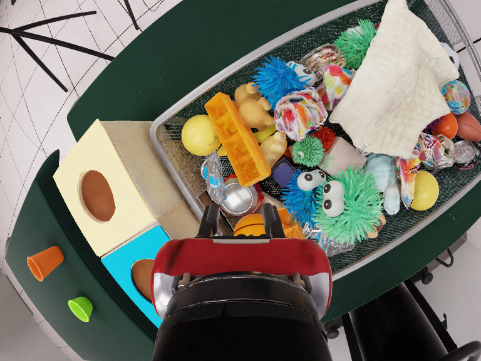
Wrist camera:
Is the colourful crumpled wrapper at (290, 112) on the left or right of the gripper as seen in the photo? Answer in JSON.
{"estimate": "right"}
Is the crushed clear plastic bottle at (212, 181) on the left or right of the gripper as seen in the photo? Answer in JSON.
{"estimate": "left"}
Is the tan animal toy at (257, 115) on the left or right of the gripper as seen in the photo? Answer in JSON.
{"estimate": "right"}
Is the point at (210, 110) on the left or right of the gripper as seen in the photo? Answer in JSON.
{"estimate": "left"}
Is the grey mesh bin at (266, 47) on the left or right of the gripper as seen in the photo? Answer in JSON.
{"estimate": "right"}
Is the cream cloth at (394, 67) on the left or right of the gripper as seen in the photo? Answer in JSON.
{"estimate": "right"}
